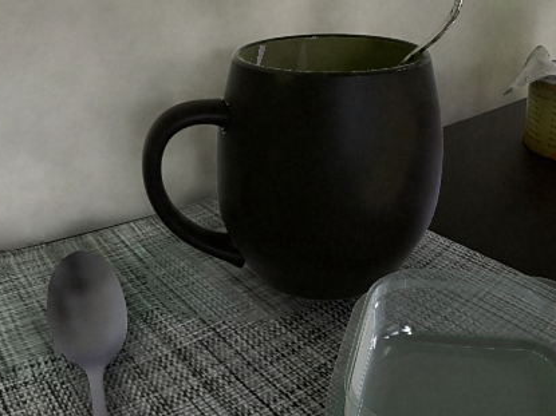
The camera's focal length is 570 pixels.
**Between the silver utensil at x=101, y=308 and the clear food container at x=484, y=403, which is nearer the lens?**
the clear food container

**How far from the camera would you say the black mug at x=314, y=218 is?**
approximately 22.2 centimetres

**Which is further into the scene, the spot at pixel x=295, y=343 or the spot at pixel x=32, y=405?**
the spot at pixel x=295, y=343

